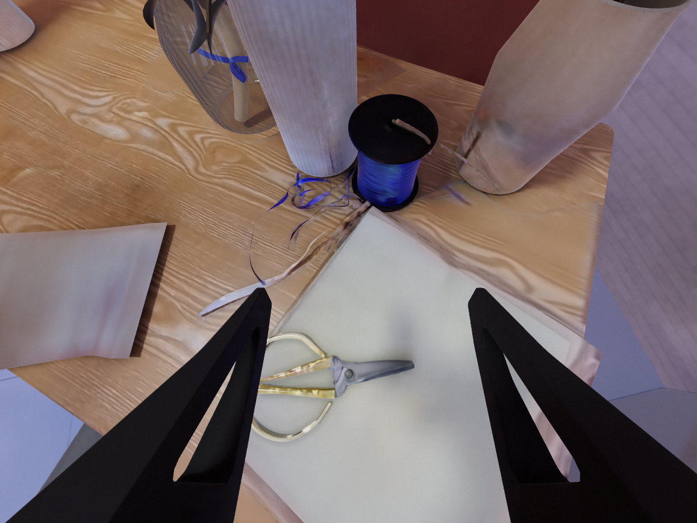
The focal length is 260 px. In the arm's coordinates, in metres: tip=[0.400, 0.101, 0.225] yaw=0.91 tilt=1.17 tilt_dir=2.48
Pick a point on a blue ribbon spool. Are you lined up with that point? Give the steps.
Blue ribbon spool: at (393, 172)
Spot straight below the gripper: (365, 319)
Error right in the image ≈ 0.029 m
Error up in the image ≈ 0.138 m
Image right, in the arm's axes = (cos(yaw), sin(yaw)) = (cos(0.91), sin(0.91)) = (0.614, 0.790)
Image up, in the arm's axes = (-sin(yaw), cos(yaw)) = (-0.790, 0.614)
Move = error right * image right + error up * image up = 0.029 * (0.614, 0.790) + 0.138 * (-0.790, 0.614) = (-0.091, 0.108) m
Target = tip + move = (0.400, 0.101) + (-0.091, 0.108) = (0.309, 0.209) m
Distance to move = sqrt((-0.091)^2 + 0.108^2) = 0.141 m
Lined up (within 0.02 m)? 0.141 >= 0.02, so no
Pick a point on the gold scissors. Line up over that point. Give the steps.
Gold scissors: at (353, 372)
Spot straight below the gripper: (365, 319)
Error right in the image ≈ -0.013 m
Error up in the image ≈ -0.050 m
Image right, in the arm's axes = (cos(yaw), sin(yaw)) = (cos(0.91), sin(0.91)) = (0.614, 0.790)
Image up, in the arm's axes = (-sin(yaw), cos(yaw)) = (-0.790, 0.614)
Move = error right * image right + error up * image up = -0.013 * (0.614, 0.790) + (-0.050) * (-0.790, 0.614) = (0.032, -0.041) m
Target = tip + move = (0.400, 0.101) + (0.032, -0.041) = (0.432, 0.060) m
Distance to move = sqrt(0.032^2 + (-0.041)^2) = 0.052 m
Already lined up (within 0.02 m)? 0.052 >= 0.02, so no
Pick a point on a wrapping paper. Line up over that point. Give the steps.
Wrapping paper: at (97, 268)
Spot straight below the gripper: (365, 319)
Error right in the image ≈ -0.307 m
Error up in the image ≈ 0.056 m
Image right, in the arm's axes = (cos(yaw), sin(yaw)) = (cos(0.91), sin(0.91)) = (0.614, 0.790)
Image up, in the arm's axes = (-sin(yaw), cos(yaw)) = (-0.790, 0.614)
Move = error right * image right + error up * image up = -0.307 * (0.614, 0.790) + 0.056 * (-0.790, 0.614) = (-0.233, -0.208) m
Target = tip + move = (0.400, 0.101) + (-0.233, -0.208) = (0.167, -0.107) m
Distance to move = sqrt((-0.233)^2 + (-0.208)^2) = 0.312 m
Already lined up (within 0.02 m)? 0.312 >= 0.02, so no
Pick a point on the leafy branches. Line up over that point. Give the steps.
Leafy branches: at (212, 13)
Spot straight below the gripper: (365, 319)
Error right in the image ≈ -0.079 m
Error up in the image ≈ 0.134 m
Image right, in the arm's axes = (cos(yaw), sin(yaw)) = (cos(0.91), sin(0.91)) = (0.614, 0.790)
Image up, in the arm's axes = (-sin(yaw), cos(yaw)) = (-0.790, 0.614)
Move = error right * image right + error up * image up = -0.079 * (0.614, 0.790) + 0.134 * (-0.790, 0.614) = (-0.154, 0.020) m
Target = tip + move = (0.400, 0.101) + (-0.154, 0.020) = (0.246, 0.121) m
Distance to move = sqrt((-0.154)^2 + 0.020^2) = 0.155 m
Already lined up (within 0.02 m)? 0.155 >= 0.02, so no
